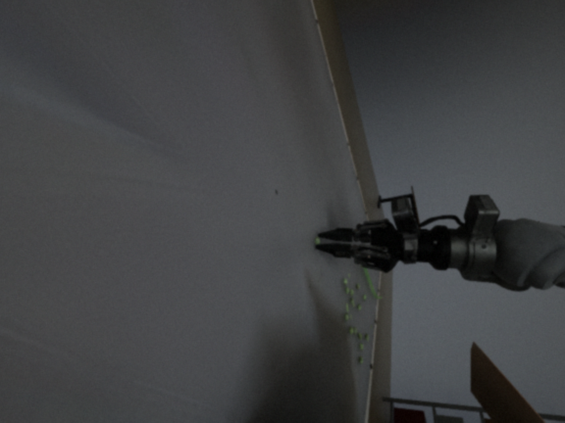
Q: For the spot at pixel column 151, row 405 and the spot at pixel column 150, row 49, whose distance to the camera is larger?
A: My answer is the spot at pixel column 150, row 49.
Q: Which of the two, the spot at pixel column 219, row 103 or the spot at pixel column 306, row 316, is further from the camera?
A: It's the spot at pixel column 306, row 316.
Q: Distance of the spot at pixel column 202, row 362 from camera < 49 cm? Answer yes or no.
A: Yes
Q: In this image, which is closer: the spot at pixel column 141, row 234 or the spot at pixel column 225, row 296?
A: Should be the spot at pixel column 141, row 234.
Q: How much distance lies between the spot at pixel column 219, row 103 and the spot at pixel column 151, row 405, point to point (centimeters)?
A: I'd say 26.5 cm.
